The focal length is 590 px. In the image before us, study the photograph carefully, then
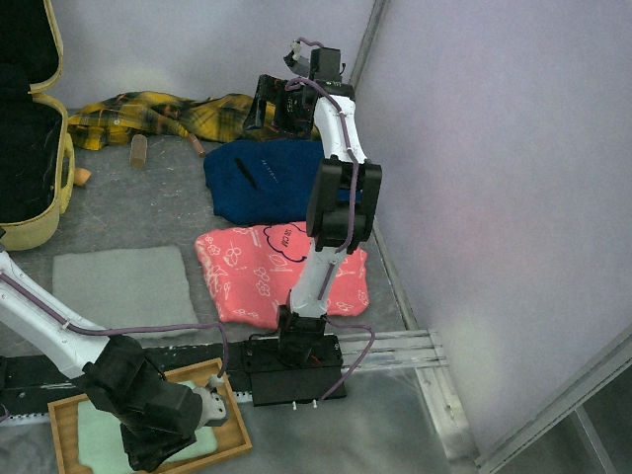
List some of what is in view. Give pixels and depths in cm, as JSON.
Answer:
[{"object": "wooden tray wall", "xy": [173, 375], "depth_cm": 106.8}, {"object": "translucent brownish cylinder", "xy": [137, 157], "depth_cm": 139.4}]

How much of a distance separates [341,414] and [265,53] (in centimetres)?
94.8

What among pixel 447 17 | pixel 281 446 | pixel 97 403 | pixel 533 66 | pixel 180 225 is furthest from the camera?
pixel 180 225

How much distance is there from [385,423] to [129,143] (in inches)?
35.79

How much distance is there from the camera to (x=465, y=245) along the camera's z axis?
1.19 meters

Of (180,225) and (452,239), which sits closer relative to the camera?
(452,239)

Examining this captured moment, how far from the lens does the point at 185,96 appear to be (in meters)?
1.60

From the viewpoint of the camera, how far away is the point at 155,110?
146.5cm

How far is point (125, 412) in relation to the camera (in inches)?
31.00

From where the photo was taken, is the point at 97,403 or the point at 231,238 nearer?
the point at 97,403

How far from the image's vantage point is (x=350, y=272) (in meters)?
1.34

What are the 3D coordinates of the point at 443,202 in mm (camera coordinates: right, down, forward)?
(275, -73, 1262)

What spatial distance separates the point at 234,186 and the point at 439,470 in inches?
29.27

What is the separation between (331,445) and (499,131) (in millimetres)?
648

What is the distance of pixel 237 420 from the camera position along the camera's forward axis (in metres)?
1.04

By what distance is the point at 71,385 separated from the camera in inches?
40.68

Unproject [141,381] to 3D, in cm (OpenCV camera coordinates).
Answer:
(-23.5, 19.5, 79.2)

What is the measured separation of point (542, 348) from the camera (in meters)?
0.98
